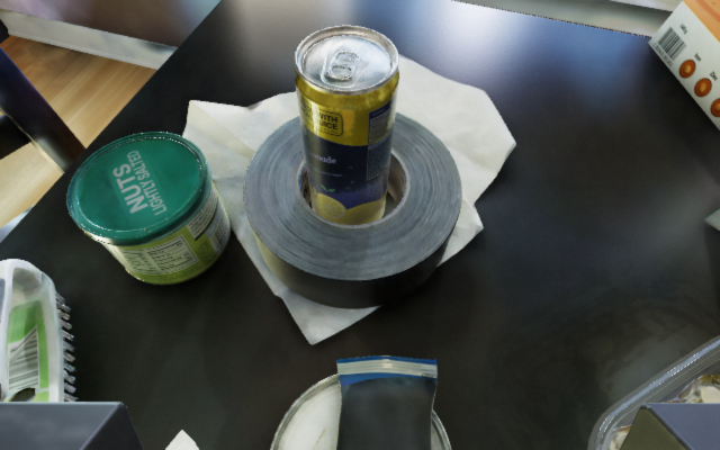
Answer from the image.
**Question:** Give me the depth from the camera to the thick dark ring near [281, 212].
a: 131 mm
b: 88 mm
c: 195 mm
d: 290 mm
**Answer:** d: 290 mm

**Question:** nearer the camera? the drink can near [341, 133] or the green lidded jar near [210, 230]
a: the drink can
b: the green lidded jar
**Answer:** a: the drink can

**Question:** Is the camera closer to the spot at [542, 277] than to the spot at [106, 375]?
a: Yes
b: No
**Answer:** b: No

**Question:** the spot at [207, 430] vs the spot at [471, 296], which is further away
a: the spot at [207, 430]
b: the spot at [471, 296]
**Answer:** b: the spot at [471, 296]

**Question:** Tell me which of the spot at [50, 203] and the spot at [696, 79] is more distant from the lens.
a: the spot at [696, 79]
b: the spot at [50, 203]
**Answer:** a: the spot at [696, 79]

